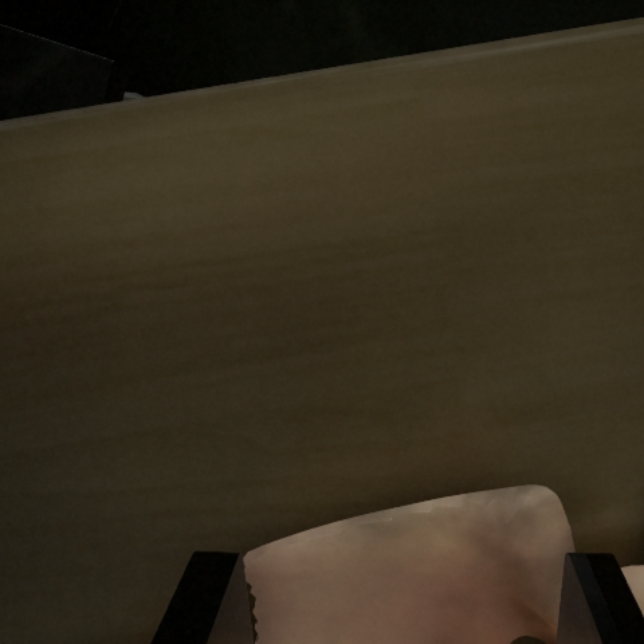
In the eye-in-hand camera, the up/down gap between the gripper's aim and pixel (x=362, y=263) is 41 millimetres up.
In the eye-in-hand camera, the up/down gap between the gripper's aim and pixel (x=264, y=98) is 78 millimetres up.
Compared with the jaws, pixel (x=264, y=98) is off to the left.
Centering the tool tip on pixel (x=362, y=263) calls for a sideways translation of 10 millimetres to the left.
